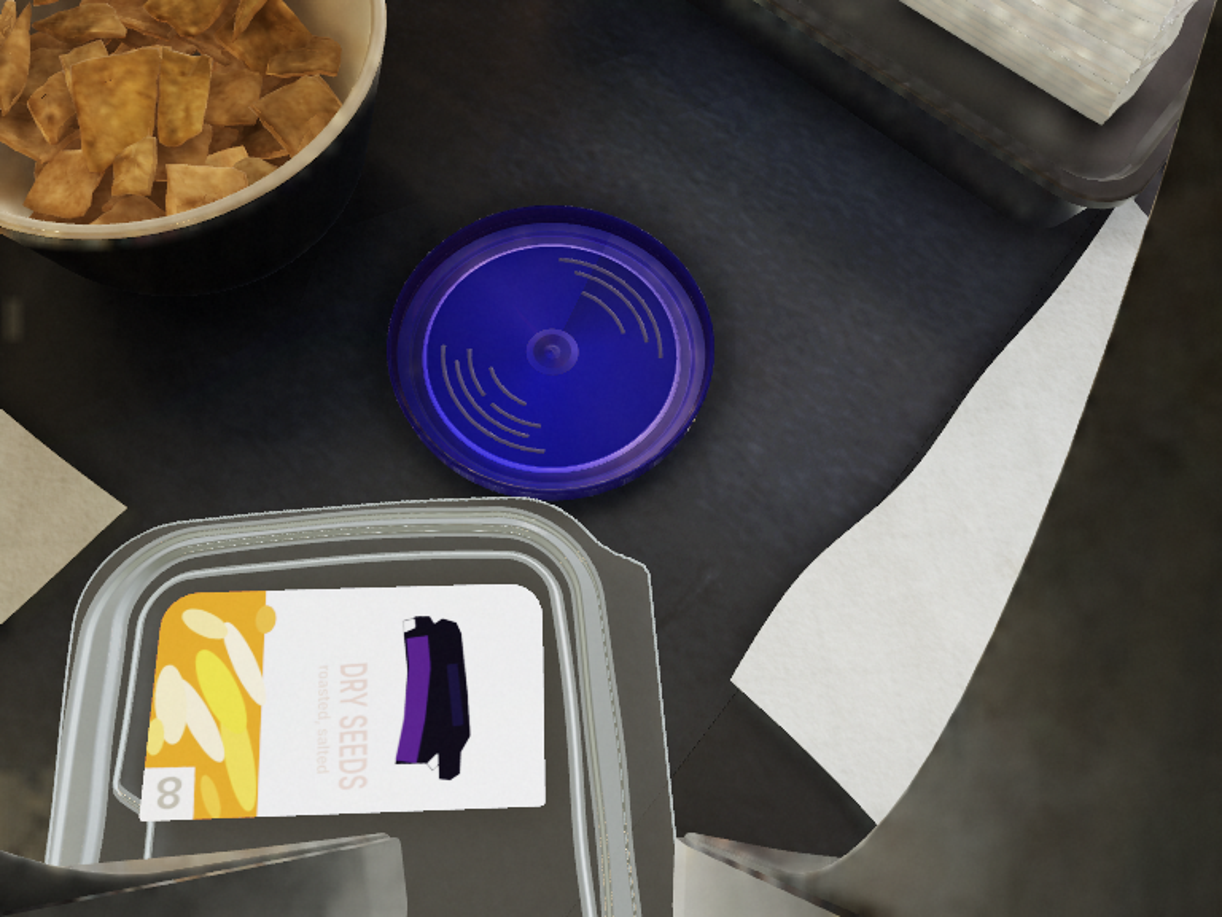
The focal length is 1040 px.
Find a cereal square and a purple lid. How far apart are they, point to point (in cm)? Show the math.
Cereal square: pixel (70, 24), depth ≈ 25.7 cm
Purple lid: pixel (538, 373), depth ≈ 27.4 cm
Offset across the image ≈ 14.3 cm
Depth offset = 27.4 − 25.7 = 1.7 cm
Straight-line distance = √(offset across the image² + depth offset²) = √(14.3² + 1.7²) = 14.4 cm
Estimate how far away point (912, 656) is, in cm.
24.9
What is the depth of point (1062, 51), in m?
0.270
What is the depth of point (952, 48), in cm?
28.9
